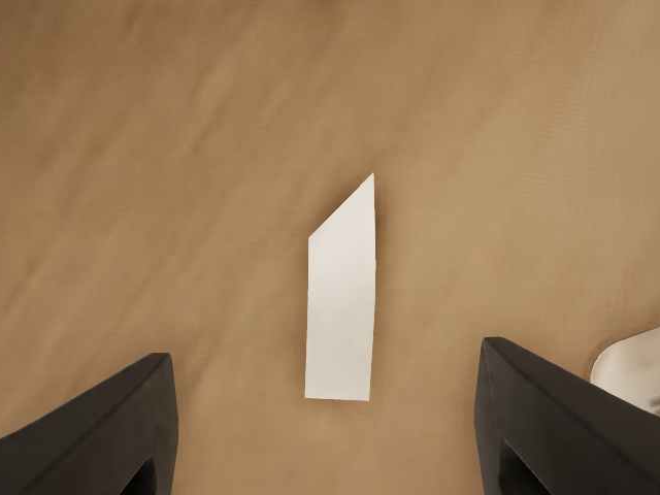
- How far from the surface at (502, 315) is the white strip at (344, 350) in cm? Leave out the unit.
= 2.9
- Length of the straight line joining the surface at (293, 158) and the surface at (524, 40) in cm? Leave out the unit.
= 4.9
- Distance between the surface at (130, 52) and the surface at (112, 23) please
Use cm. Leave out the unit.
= 0.7
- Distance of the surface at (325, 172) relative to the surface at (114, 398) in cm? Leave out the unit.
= 7.1
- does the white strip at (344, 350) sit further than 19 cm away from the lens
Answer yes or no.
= no
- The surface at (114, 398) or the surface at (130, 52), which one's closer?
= surface at (114, 398)
